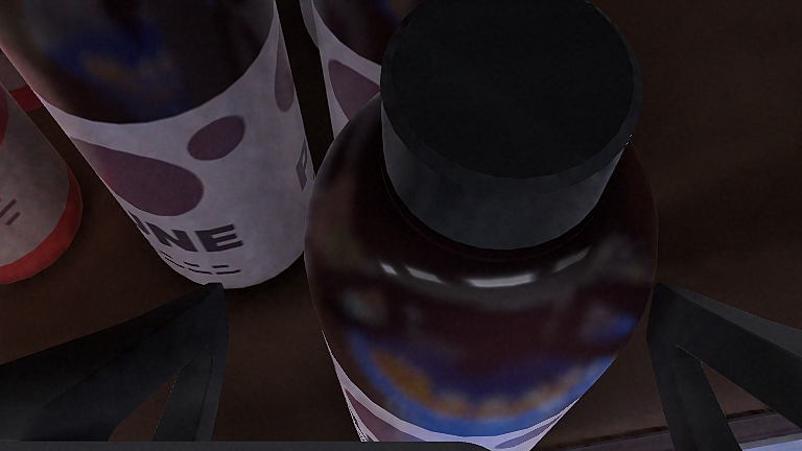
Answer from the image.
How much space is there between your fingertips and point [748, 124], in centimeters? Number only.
21.4

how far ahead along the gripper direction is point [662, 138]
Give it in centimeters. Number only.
16.1

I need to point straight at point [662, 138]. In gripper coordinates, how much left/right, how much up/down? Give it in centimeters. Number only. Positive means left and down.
[-9.9, 2.6]

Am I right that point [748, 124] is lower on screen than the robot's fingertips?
no

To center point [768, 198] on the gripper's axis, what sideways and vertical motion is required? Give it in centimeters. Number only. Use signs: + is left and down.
[-13.6, 4.3]

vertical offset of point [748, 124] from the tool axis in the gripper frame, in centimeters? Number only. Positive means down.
2.2

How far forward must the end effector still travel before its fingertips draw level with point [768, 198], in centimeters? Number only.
13.9

